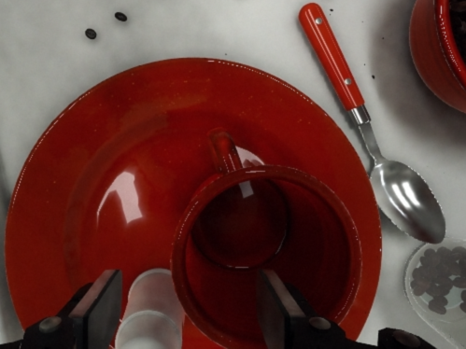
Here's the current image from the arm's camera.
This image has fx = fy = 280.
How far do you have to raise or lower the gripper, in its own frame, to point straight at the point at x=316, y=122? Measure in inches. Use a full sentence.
The gripper's vertical error to the point at x=316, y=122, expressed in its own frame, is 3.2 inches up.
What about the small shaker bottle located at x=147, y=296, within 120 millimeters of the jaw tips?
yes
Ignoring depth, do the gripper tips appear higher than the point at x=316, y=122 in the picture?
No.
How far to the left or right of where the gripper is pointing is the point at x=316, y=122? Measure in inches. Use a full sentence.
The horizontal offset in the image from the tool tip to the point at x=316, y=122 is 3.4 inches to the right.
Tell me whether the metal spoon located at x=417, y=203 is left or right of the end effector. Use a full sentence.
Aligning the TCP with the metal spoon located at x=417, y=203 requires a shift to the right.
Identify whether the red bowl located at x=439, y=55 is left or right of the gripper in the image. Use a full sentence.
In the photo, the red bowl located at x=439, y=55 is found to the right of the gripper.
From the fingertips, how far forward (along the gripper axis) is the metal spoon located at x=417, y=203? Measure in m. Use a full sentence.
Only counting the approach direction, the metal spoon located at x=417, y=203 is forward of the fingertip plane by 0.084 meters.
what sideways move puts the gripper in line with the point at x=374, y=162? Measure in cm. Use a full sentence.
Taken left-right from the claw, the point at x=374, y=162 is located 14.1 centimeters to the right.
